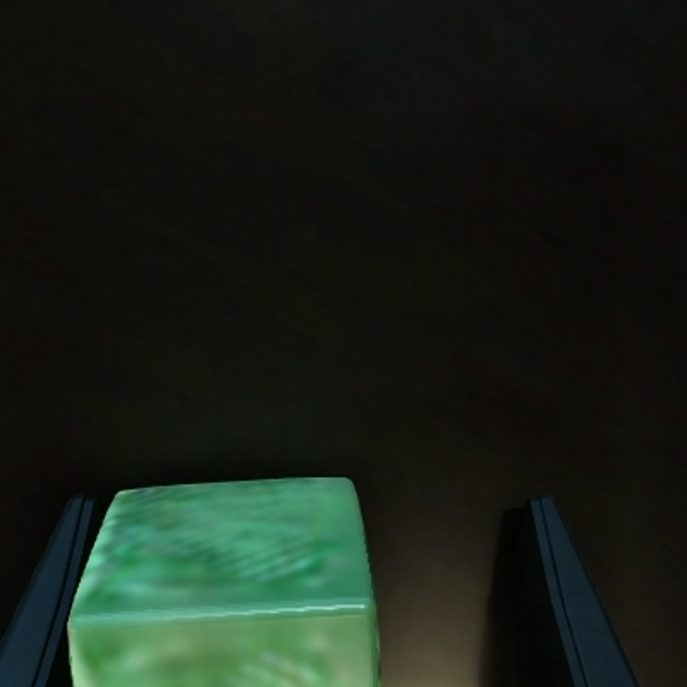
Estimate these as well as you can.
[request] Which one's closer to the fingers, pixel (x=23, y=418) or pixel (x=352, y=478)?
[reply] Pixel (x=352, y=478)
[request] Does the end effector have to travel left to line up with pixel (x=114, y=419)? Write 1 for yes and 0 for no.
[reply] 1
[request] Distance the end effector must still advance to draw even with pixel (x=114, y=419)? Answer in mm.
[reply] Roughly 8 mm
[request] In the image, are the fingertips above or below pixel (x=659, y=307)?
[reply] Below
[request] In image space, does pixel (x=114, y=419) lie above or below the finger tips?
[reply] Above
